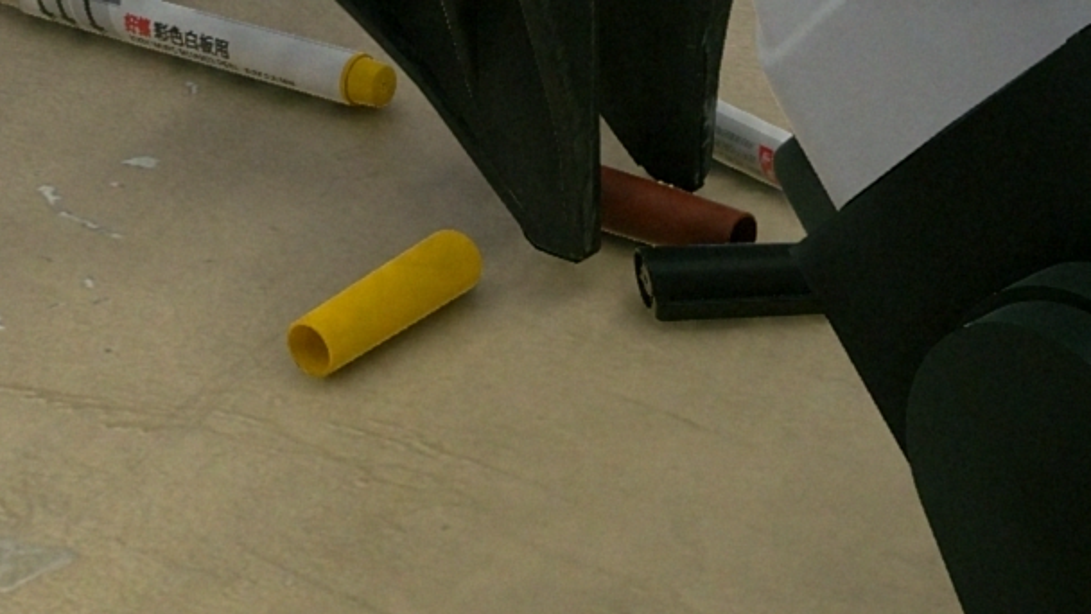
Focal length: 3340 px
Edge to edge, the yellow pen cap at (349, 334) spans 11 millimetres.
Looking through the camera, the white pen at (349, 78) is about 682 millimetres away.
The straight-line distance between the white pen at (349, 78) and the black pen cap at (724, 295) is 119 millimetres.
